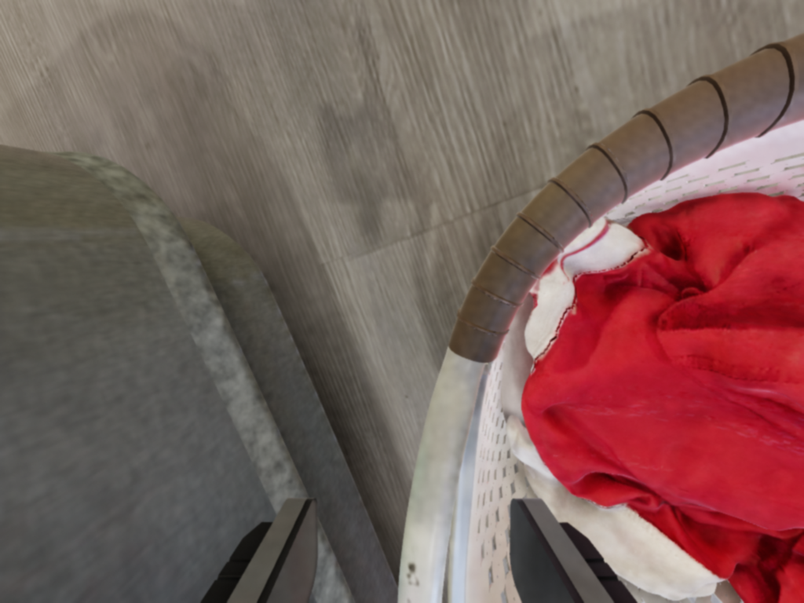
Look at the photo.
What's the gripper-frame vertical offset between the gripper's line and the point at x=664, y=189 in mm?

up: 100

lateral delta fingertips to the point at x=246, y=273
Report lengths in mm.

left: 97

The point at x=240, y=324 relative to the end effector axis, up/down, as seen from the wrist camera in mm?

up: 44

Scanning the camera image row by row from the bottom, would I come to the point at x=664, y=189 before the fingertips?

no

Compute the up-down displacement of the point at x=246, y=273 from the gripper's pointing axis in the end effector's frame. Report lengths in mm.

up: 73

